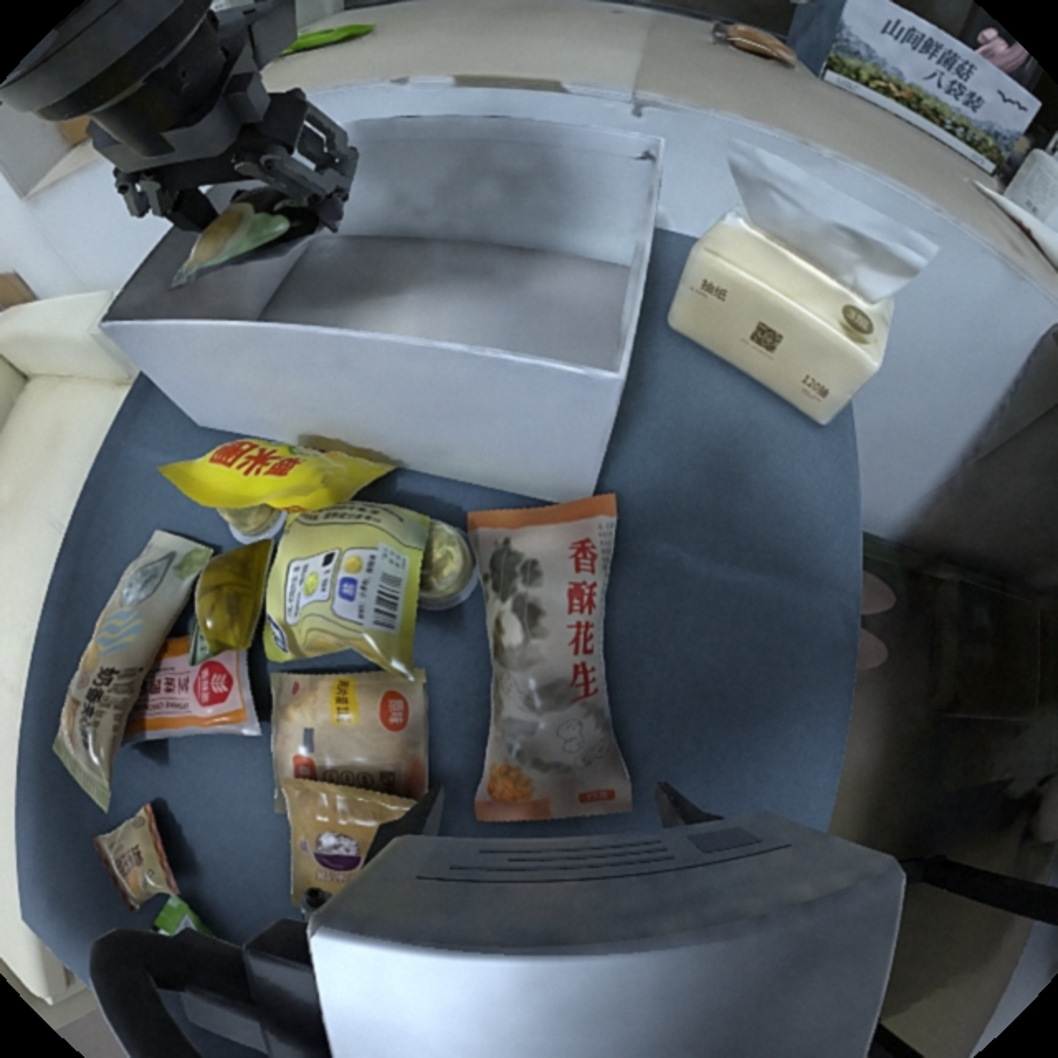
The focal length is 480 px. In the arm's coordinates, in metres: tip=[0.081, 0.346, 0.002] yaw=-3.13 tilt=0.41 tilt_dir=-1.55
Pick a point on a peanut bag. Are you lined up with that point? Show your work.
Peanut bag: pixel (529, 748)
Going straight down, the gripper lands at: (545, 767)
Gap right in the image ≈ -0.007 m
Gap up in the image ≈ 0.009 m
Image right, in the arm's axes = (cos(yaw), sin(yaw)) = (cos(-3.13), sin(-3.13)) = (-1.000, -0.012)
Image up, in the arm's axes = (-sin(yaw), cos(yaw)) = (0.012, -1.000)
Move = gap right × image right + gap up × image up = -0.007 × (-1.000, -0.012) + 0.009 × (0.012, -1.000) = (0.007, -0.009) m
New position = tip + move = (0.081, 0.346) + (0.007, -0.009) = (0.088, 0.337) m
Distance to move = √(0.007² + (-0.009)²) = 0.011 m
Lined up (within 0.02 m)? 0.011 < 0.02, so yes
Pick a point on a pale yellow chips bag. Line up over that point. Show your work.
Pale yellow chips bag: pixel (341, 559)
Going straight down, the gripper lands at: (545, 767)
Gap right in the image ≈ -0.091 m
Gap up in the image ≈ 0.090 m
Image right, in the arm's axes = (cos(yaw), sin(yaw)) = (cos(-3.13), sin(-3.13)) = (-1.000, -0.012)
Image up, in the arm's axes = (-sin(yaw), cos(yaw)) = (0.012, -1.000)
Move = gap right × image right + gap up × image up = -0.091 × (-1.000, -0.012) + 0.090 × (0.012, -1.000) = (0.092, -0.089) m
New position = tip + move = (0.081, 0.346) + (0.092, -0.089) = (0.173, 0.257) m
Distance to move = √(0.092² + (-0.089)²) = 0.128 m
Already lined up (within 0.02 m)? 0.128 ≥ 0.02, so no
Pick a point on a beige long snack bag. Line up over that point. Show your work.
Beige long snack bag: pixel (118, 635)
Going straight down, the gripper lands at: (545, 767)
Gap right in the image ≈ -0.246 m
Gap up in the image ≈ 0.043 m
Image right, in the arm's axes = (cos(yaw), sin(yaw)) = (cos(-3.13), sin(-3.13)) = (-1.000, -0.012)
Image up, in the arm's axes = (-sin(yaw), cos(yaw)) = (0.012, -1.000)
Move = gap right × image right + gap up × image up = -0.246 × (-1.000, -0.012) + 0.043 × (0.012, -1.000) = (0.247, -0.040) m
New position = tip + move = (0.081, 0.346) + (0.247, -0.040) = (0.328, 0.306) m
Distance to move = √(0.247² + (-0.040)²) = 0.250 m
Already lined up (within 0.02 m)? 0.250 ≥ 0.02, so no
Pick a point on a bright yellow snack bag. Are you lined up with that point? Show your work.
Bright yellow snack bag: pixel (230, 473)
Going straight down, the gripper lands at: (545, 767)
Gap right in the image ≈ -0.145 m
Gap up in the image ≈ 0.123 m
Image right, in the arm's axes = (cos(yaw), sin(yaw)) = (cos(-3.13), sin(-3.13)) = (-1.000, -0.012)
Image up, in the arm's axes = (-sin(yaw), cos(yaw)) = (0.012, -1.000)
Move = gap right × image right + gap up × image up = -0.145 × (-1.000, -0.012) + 0.123 × (0.012, -1.000) = (0.146, -0.121) m
New position = tip + move = (0.081, 0.346) + (0.146, -0.121) = (0.227, 0.225) m
Distance to move = √(0.146² + (-0.121)²) = 0.190 m
Lined up (within 0.02 m)? 0.190 ≥ 0.02, so no
